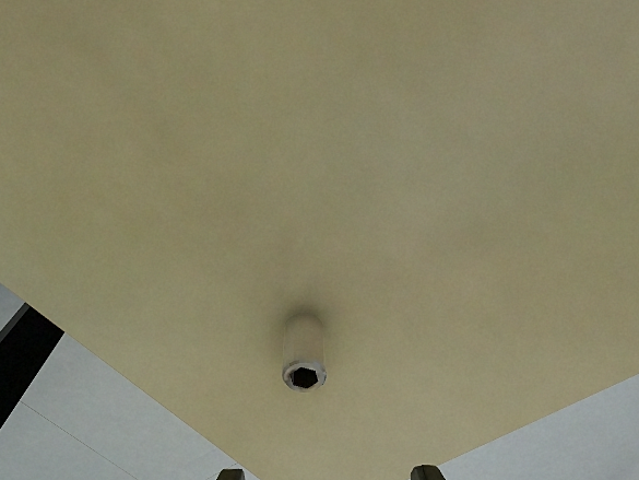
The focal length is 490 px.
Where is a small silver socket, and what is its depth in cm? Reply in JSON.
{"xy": [311, 360], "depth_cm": 13.0}
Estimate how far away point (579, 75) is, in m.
0.113
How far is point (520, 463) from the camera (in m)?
1.320
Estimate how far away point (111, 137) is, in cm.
12.1
